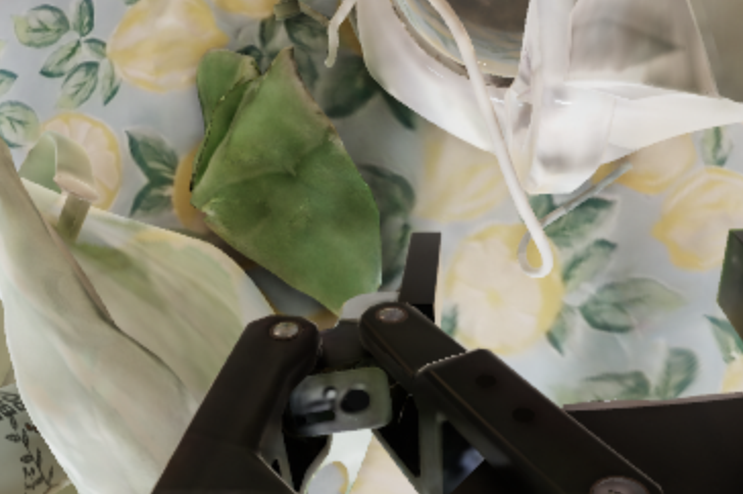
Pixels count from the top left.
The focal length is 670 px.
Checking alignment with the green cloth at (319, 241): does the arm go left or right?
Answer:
left
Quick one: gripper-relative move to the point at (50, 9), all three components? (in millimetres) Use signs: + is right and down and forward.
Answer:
-323, -53, 256
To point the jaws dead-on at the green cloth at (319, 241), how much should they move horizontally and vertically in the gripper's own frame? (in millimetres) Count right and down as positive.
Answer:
-113, 81
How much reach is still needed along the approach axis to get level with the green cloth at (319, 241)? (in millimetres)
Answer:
182
